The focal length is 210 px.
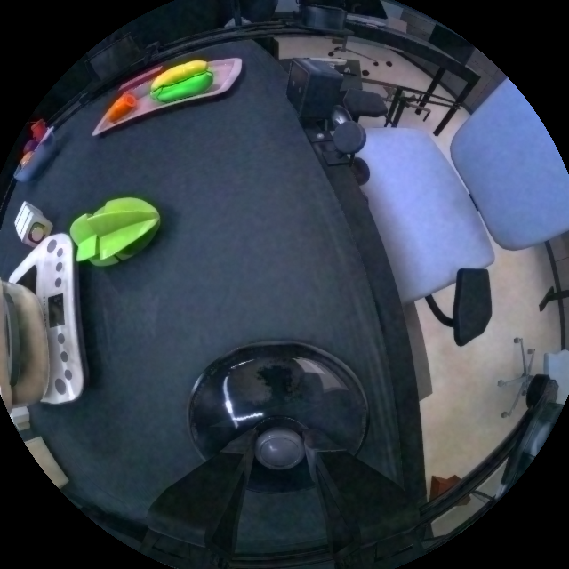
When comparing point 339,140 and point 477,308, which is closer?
point 339,140

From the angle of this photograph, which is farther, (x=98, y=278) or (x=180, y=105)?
(x=180, y=105)

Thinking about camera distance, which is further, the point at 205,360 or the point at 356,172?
the point at 356,172

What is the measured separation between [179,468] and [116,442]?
67mm

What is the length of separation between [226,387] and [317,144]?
7.88 inches

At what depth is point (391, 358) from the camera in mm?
125

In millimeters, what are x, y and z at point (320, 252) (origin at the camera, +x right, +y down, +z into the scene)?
(24, -21, 137)

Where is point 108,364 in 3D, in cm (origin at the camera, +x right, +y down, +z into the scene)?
(-14.2, 6.4, 11.8)

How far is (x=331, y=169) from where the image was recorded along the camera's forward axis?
5.96 inches

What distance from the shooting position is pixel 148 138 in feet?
0.525

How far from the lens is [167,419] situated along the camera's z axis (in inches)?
4.45

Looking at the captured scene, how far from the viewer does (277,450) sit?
3.37 inches

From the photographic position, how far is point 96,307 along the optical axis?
126 mm

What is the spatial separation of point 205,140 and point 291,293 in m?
0.165

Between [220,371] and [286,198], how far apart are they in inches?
4.87

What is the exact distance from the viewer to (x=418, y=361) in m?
0.504

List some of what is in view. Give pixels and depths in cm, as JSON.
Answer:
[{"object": "green toy star fruit", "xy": [82, 230], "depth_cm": 9.4}, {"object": "orange toy food", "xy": [120, 114], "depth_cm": 15.8}]

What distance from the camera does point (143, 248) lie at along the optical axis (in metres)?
0.133
